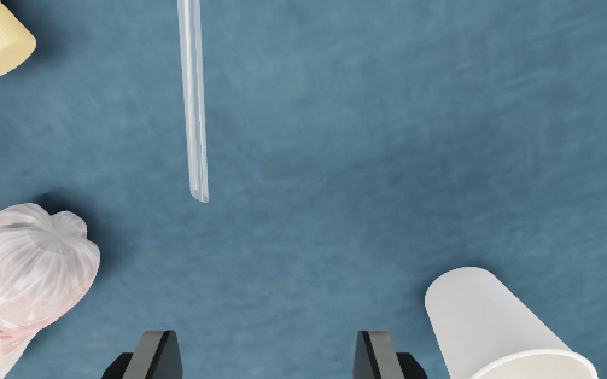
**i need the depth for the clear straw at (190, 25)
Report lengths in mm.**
177 mm

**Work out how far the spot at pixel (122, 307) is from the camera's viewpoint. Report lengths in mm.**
263 mm

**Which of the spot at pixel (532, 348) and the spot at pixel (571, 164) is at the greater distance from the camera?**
The spot at pixel (571, 164)

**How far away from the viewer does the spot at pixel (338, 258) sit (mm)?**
254 mm

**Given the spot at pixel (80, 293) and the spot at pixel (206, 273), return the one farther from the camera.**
The spot at pixel (206, 273)

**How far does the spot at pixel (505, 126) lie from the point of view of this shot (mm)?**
219 mm

